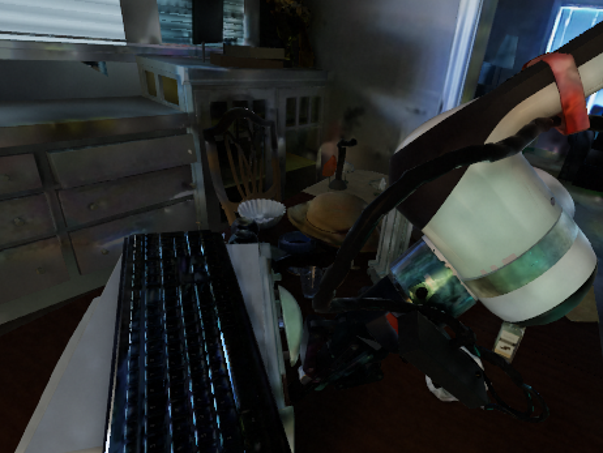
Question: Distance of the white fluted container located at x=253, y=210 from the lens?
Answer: Roughly 1194 mm.

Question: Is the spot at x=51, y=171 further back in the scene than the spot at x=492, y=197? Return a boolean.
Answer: True

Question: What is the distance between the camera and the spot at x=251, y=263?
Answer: Roughly 606 mm.

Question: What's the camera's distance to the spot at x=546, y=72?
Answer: Roughly 206 mm.

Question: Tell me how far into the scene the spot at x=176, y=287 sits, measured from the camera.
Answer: Roughly 520 mm.

